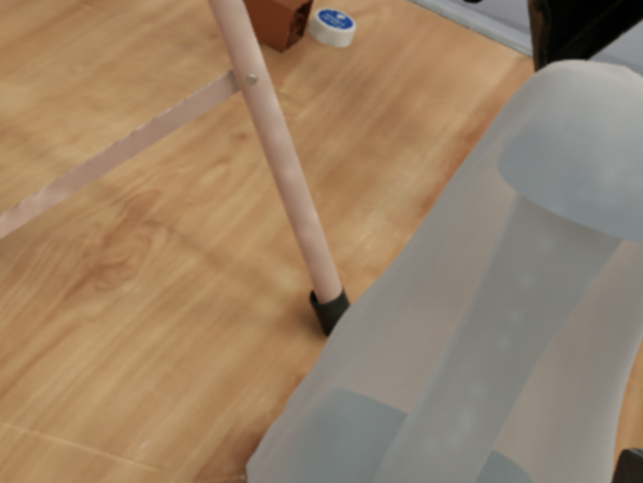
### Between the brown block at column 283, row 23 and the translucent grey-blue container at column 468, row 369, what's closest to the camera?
the translucent grey-blue container

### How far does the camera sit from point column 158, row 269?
50.1 centimeters

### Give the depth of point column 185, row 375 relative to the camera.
45.7 centimeters

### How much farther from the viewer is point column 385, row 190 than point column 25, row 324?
15.8 centimeters

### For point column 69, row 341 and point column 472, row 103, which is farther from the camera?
point column 472, row 103

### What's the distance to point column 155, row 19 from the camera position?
67.7 centimeters

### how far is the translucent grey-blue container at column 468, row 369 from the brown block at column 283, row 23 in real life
41.5 centimeters

